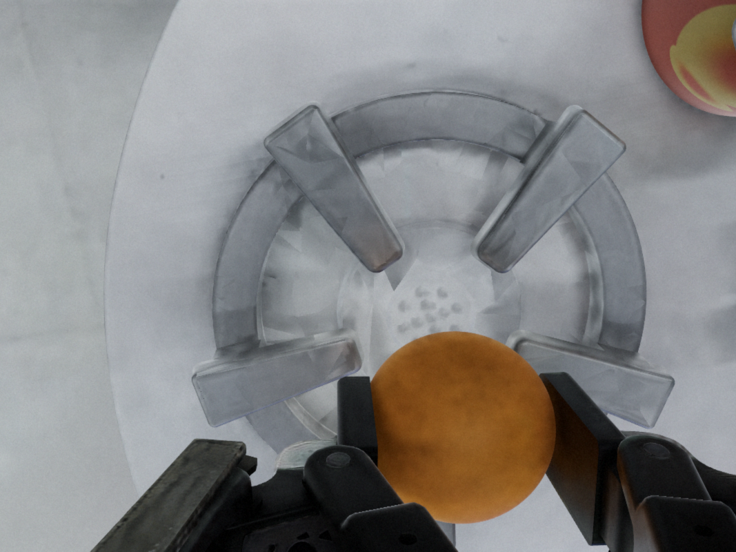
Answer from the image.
Input: checking depth order, the surface at (172, 403) or the surface at (202, 537) nearer the camera?
Output: The surface at (202, 537) is nearer the lens.
Input: Which one is closer to the lens, the surface at (289, 508) or the surface at (454, 89), in this image?
Output: The surface at (289, 508) is the nearer one.
Input: depth from camera for the surface at (230, 149)
Output: The surface at (230, 149) sits about 209 mm away.
Input: Report the depth value at the surface at (690, 145).
Output: I'd estimate 216 mm.
Input: At what distance from the camera does the surface at (546, 180) appear?
Output: It's about 191 mm away.
